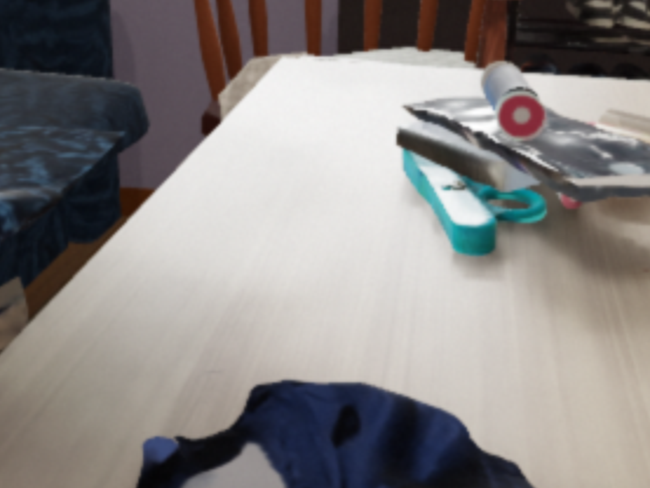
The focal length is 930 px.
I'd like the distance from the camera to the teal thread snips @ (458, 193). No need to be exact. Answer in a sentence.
I'd estimate 37cm.
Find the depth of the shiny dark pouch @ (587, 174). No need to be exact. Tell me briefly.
About 33cm.
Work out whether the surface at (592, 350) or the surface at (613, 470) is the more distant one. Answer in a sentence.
The surface at (592, 350) sits farther back.
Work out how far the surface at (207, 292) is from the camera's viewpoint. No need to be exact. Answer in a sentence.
The depth is 32cm.
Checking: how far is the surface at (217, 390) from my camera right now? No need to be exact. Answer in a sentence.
It's about 26cm away.
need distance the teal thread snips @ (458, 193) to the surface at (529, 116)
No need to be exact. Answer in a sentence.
I'd say 4cm.
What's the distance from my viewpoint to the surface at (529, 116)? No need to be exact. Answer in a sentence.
The surface at (529, 116) sits about 35cm away.
